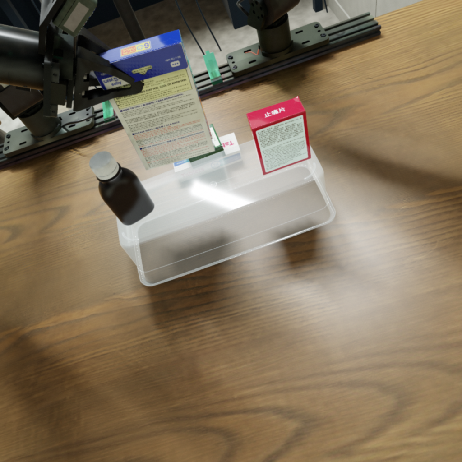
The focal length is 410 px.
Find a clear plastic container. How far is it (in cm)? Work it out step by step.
Location: (237, 208)
Opposite edges: (120, 243), (323, 170)
Size in the image = √((323 - 120)² + (243 - 170)²) = 216 px
Actual size ≈ 29.3 cm
Depth = focal length × actual size / size in the image = 410 × 29.3 / 216 = 55.6 cm
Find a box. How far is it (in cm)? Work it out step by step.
Location: (171, 110)
Opposite edges: (116, 114), (197, 89)
Size in the image = √((197 - 116)² + (114 - 89)²) = 85 px
Actual size ≈ 10.2 cm
Depth = focal length × actual size / size in the image = 410 × 10.2 / 85 = 49.2 cm
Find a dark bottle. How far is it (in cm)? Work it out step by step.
Location: (128, 209)
Opposite edges: (107, 205), (141, 182)
Size in the image = √((141 - 107)² + (205 - 182)²) = 41 px
Actual size ≈ 5.2 cm
Depth = focal length × actual size / size in the image = 410 × 5.2 / 41 = 52.0 cm
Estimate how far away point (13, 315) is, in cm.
66.4
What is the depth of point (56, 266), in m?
0.698
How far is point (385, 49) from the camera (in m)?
0.797
